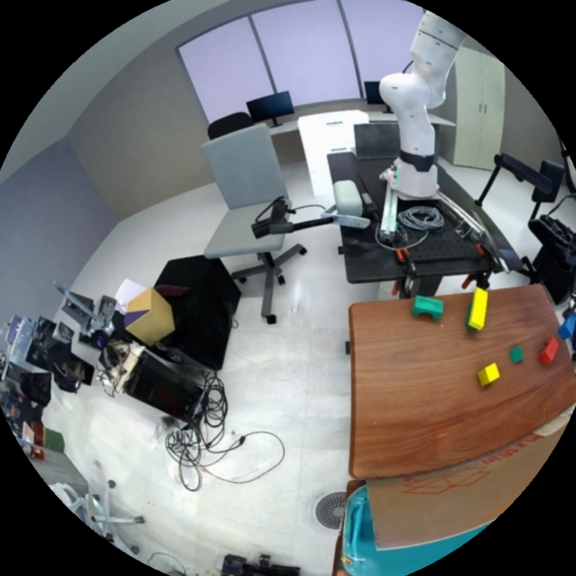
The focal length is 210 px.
Query: How far does the camera sit from the chair located at [251, 164]?
Result: 1167 millimeters
Query: I want to know how far the spot at [280, 247] is from the camera.
Result: 1100 millimeters
Query: Out of the spot at [163, 373] and the green arch block located at [430, 307], which one is the farther away?
Result: the spot at [163, 373]
Query: Depth to the spot at [349, 217], please.
Result: 569 millimeters
Query: Please report the distance between the lens and the black computer located at [167, 395].
Result: 879 millimeters
